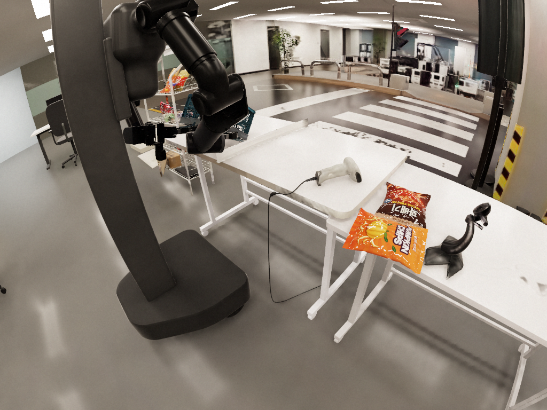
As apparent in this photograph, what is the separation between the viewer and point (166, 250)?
51.79 inches

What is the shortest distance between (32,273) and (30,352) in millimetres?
834

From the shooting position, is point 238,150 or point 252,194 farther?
point 252,194

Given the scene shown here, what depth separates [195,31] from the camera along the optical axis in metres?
0.501

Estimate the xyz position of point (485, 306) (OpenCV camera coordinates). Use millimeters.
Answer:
(516, 247, 440)

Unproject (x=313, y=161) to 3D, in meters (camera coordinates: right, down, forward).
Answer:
(0.158, -0.173, 1.004)

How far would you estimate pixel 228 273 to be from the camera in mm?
1170

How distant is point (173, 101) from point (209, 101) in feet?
4.982

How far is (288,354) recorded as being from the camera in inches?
42.26

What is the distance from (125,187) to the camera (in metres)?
0.781

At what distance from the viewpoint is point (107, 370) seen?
946 mm

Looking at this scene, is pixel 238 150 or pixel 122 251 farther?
pixel 238 150

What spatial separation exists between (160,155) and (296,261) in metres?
1.002

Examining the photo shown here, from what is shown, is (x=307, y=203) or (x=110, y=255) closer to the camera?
(x=307, y=203)

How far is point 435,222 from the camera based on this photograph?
0.711 meters

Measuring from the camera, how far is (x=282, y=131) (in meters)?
1.254

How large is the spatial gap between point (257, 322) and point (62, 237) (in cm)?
203.3
